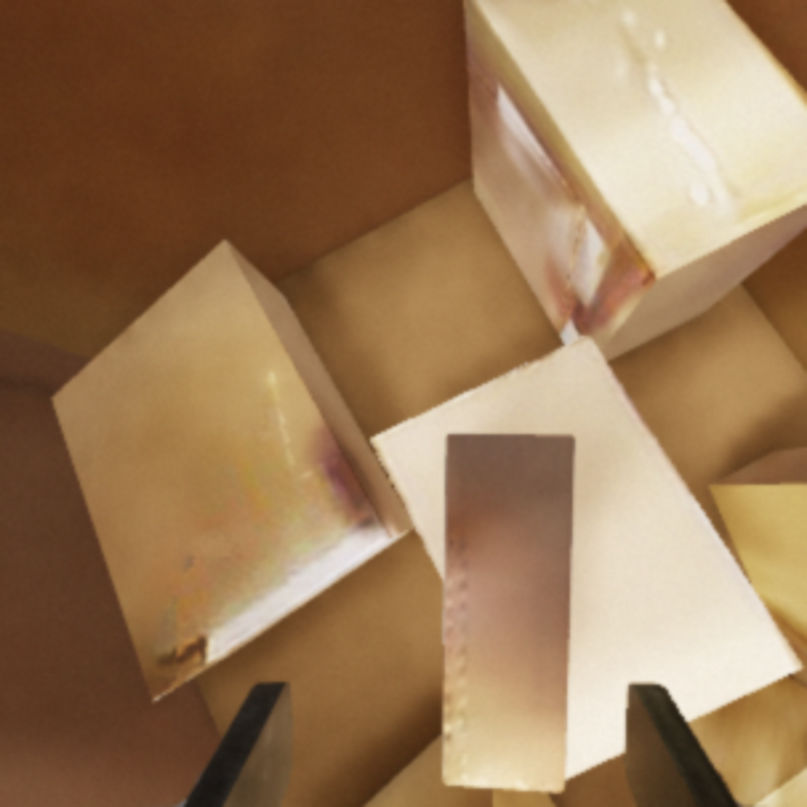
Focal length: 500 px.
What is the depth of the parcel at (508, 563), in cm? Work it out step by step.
True size ≈ 12.9 cm
Opposite edges: (505, 787), (510, 434)
Size in the image = √((510 − 505)² + (787 − 434)²) = 353 px
Distance = focal length × true size / size in the image = 500 × 12.9 / 353 = 18.3 cm
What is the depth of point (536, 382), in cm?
28.6
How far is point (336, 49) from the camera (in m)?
0.29
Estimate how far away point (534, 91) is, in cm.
26.5
